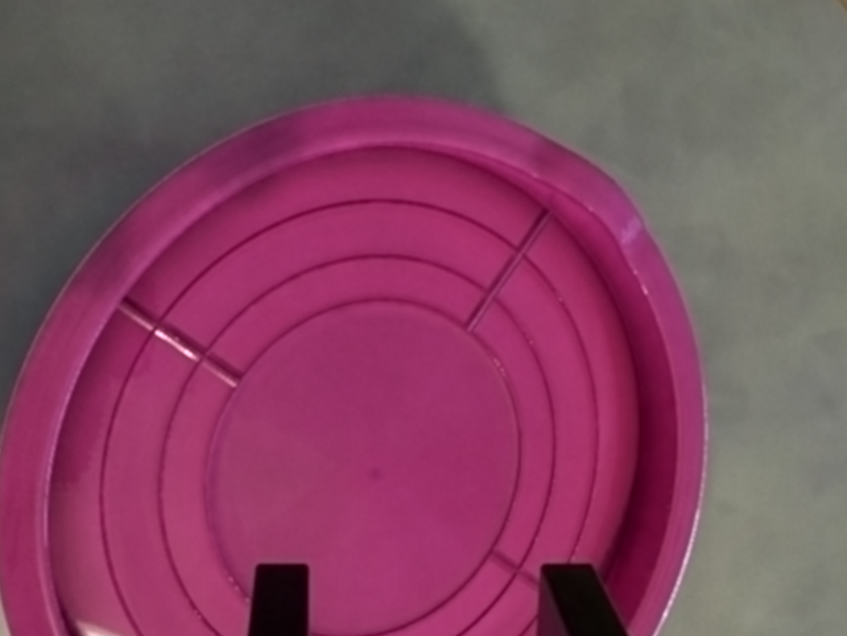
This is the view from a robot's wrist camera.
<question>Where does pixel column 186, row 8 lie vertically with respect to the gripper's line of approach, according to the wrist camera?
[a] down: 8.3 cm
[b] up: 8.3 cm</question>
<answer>b</answer>
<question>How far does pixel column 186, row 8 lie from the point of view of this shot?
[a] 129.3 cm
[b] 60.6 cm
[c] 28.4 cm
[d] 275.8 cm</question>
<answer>c</answer>
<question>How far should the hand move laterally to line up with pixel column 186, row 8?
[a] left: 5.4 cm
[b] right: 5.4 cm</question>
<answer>a</answer>
